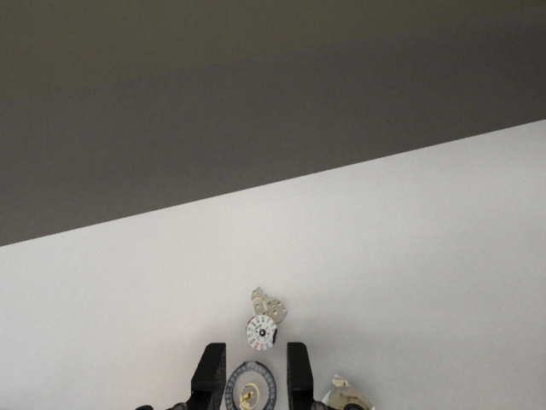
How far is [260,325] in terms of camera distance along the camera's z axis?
0.351ft

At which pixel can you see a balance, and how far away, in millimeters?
(243, 406), 94 millimeters

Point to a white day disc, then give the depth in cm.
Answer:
[258,328], 10.7 cm

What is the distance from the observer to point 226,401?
9.6cm

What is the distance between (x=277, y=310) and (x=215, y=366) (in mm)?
45

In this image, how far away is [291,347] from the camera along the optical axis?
0.267 ft

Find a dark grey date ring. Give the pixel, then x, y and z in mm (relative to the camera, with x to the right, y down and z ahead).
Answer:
(270, 402), at (-1, 96, 96)

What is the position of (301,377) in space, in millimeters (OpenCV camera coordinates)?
(10, 59, 68)

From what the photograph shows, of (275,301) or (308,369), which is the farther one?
(275,301)

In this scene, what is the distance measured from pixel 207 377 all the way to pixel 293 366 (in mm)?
30

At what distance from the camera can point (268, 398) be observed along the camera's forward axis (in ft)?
0.317

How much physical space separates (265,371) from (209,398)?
4.6 cm

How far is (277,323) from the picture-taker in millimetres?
108

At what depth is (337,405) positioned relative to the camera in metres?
0.092

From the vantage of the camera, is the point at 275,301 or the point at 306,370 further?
the point at 275,301

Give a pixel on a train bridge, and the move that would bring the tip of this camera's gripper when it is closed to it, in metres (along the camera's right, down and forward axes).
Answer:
(277, 315), offset (0.010, -0.006, 0.028)

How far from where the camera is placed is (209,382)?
0.066 meters

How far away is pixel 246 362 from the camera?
102 millimetres

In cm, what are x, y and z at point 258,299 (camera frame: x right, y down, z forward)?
(-0.9, 5.4, 11.3)
